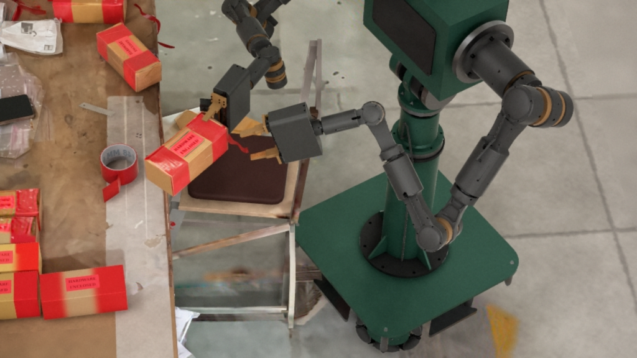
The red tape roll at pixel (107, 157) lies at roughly 362 cm from the camera.
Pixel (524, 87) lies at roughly 322 cm from the camera.
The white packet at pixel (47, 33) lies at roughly 391 cm from the camera.
